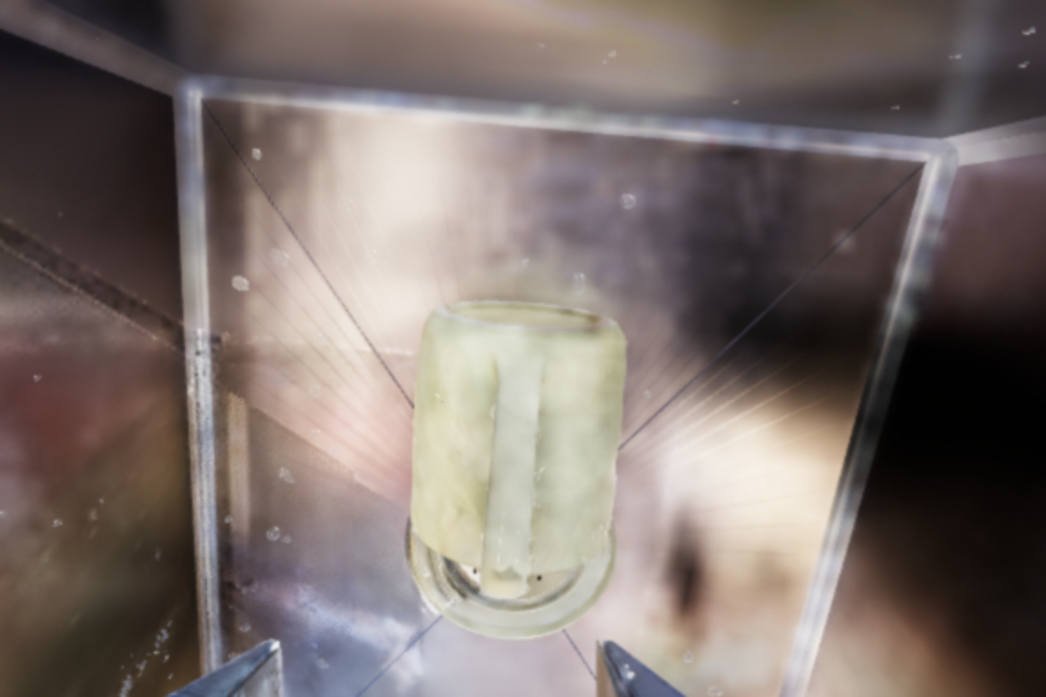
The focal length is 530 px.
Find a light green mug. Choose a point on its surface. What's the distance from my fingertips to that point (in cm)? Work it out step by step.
Where the fingertips would meet: pixel (441, 682), depth ≈ 8.7 cm
Light green mug: pixel (545, 496), depth ≈ 18.7 cm
Ahead = object depth − fingertip depth = 18.7 − 8.7 = 10.0 cm
Right of the fingertips ≈ 2.7 cm
Down from the fingertips ≈ -0.5 cm
Straight-line distance = √(ahead² + right² + down²) = √(10.0² + 2.7² + (-0.5)²) = 10.4 cm
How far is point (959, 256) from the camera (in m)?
0.22
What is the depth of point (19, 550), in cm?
18.0
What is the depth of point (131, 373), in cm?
22.6
